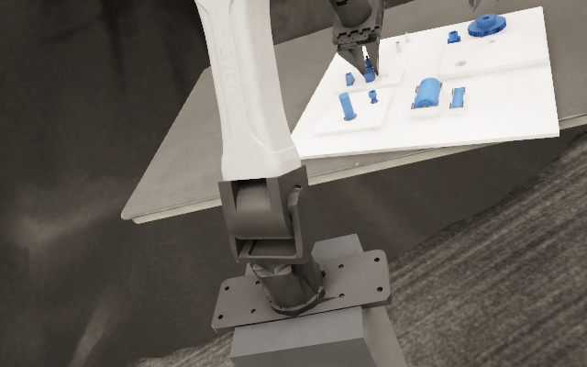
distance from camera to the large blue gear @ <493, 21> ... 78.8 centimetres
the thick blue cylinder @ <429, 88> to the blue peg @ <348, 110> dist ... 12.4 centimetres
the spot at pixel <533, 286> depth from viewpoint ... 122.4 centimetres
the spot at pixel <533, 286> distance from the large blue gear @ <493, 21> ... 76.7 centimetres
